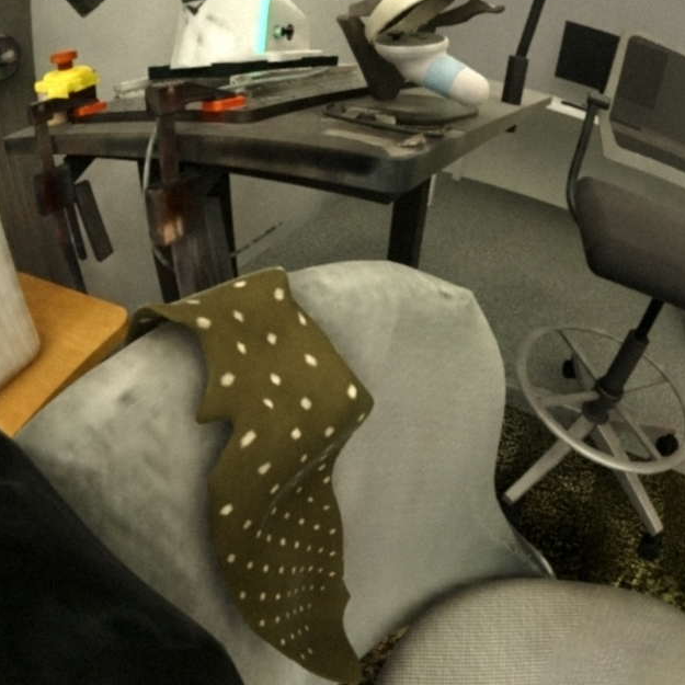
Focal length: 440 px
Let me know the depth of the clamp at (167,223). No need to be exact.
34 centimeters
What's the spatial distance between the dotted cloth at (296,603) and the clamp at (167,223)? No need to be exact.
30 centimeters
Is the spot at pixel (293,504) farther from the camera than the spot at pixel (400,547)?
nope
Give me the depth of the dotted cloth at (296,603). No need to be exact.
19 centimeters
